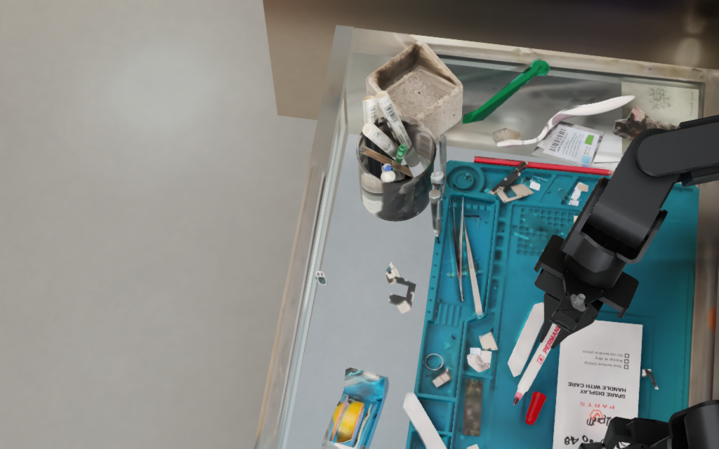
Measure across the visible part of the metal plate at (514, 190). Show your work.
Real size: about 3.5 cm
Edge pixels: (500, 197), (527, 187)
Size in pixels = sqrt((527 - 500)^2 + (197 - 187)^2) = 29 px
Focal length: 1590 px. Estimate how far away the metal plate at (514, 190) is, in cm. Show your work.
Depth = focal length * real size / size in pixels = 1590 * 3.5 / 29 = 191.9 cm
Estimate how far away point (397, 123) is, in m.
1.829
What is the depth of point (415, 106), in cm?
194.8
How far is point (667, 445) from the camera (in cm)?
153.1
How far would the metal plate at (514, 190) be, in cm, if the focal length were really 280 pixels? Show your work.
Depth = focal length * real size / size in pixels = 280 * 3.5 / 29 = 33.8 cm
